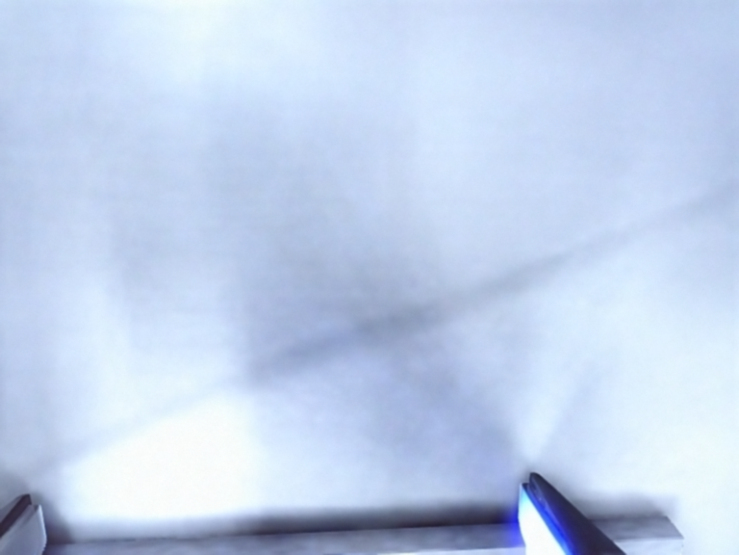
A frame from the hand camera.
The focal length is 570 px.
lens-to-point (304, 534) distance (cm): 10
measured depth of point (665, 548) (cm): 10
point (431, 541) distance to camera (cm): 10
